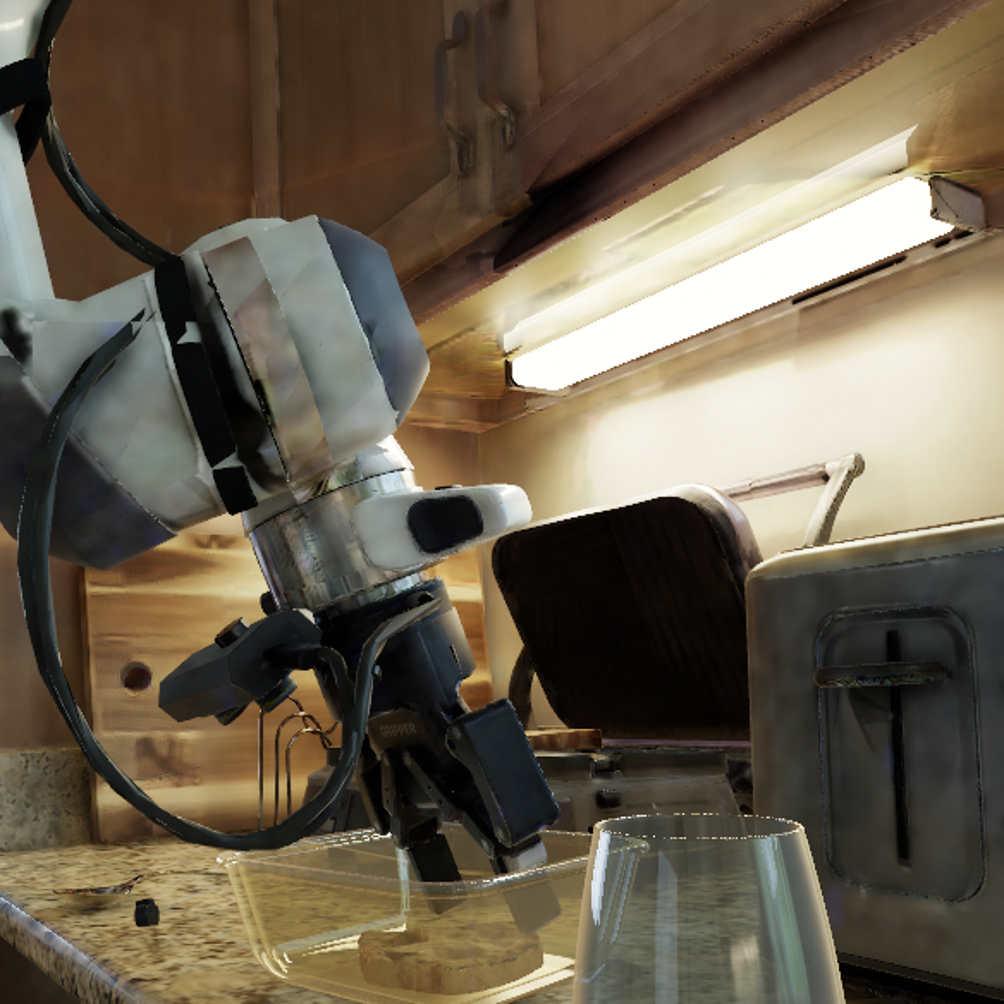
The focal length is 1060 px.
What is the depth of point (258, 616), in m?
1.15
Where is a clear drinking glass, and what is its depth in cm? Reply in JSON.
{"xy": [690, 920], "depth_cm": 31.4}
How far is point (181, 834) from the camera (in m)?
0.34
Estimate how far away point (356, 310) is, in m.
0.38
